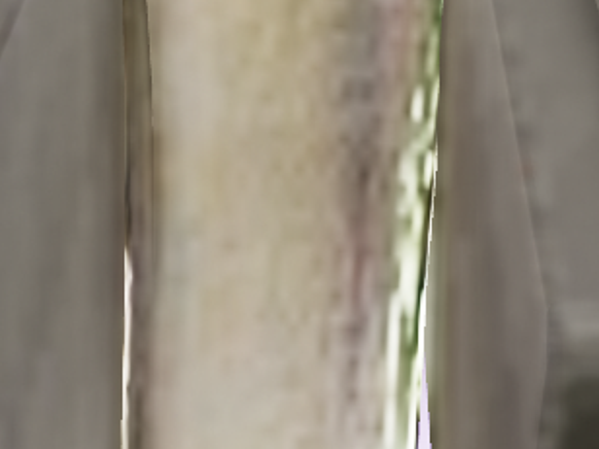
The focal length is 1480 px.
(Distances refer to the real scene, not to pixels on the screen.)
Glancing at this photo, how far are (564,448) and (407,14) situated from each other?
0.04m

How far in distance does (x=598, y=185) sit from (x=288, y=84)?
0.03 metres

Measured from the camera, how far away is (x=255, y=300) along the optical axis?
0.06 metres

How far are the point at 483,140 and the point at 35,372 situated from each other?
1.6 centimetres

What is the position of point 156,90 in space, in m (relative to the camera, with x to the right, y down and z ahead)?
(-0.006, -0.005, 0.062)

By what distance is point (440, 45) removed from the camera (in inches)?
2.59

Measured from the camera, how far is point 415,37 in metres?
0.07

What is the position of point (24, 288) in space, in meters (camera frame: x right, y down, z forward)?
(-0.008, 0.002, 0.044)

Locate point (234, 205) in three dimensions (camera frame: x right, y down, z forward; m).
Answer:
(-0.003, -0.001, 0.062)

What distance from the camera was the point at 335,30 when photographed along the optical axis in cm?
6.4

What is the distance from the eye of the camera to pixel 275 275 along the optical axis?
6.2cm

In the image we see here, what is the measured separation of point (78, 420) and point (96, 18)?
1.5cm

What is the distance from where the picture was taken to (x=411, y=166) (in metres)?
0.07

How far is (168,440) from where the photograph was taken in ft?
0.20

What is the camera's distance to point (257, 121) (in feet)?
0.20

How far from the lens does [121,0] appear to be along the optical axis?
63 mm
